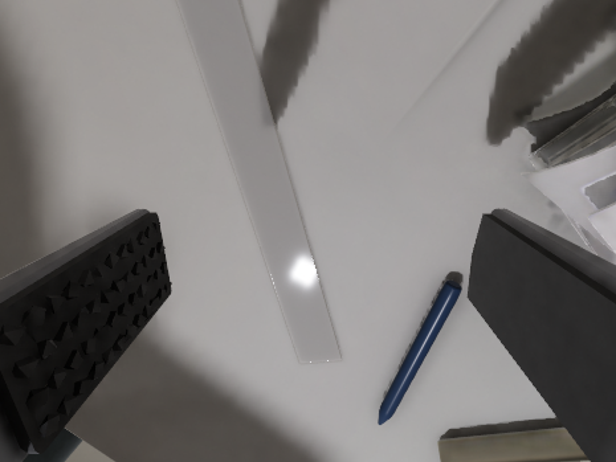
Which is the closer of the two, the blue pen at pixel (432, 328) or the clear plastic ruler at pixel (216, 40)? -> the clear plastic ruler
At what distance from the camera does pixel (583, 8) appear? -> 0.114 metres
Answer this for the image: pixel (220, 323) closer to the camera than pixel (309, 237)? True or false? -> false
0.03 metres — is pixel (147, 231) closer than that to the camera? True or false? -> false
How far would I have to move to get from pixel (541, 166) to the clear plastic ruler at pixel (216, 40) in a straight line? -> 0.134 metres
